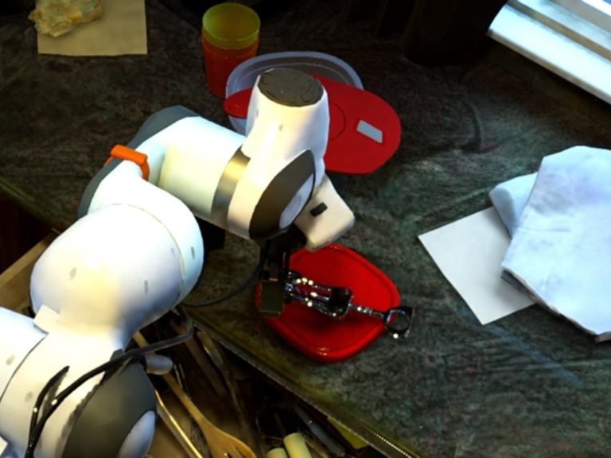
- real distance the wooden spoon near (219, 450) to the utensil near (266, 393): 12 cm
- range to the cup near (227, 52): 209 cm
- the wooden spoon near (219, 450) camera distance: 195 cm
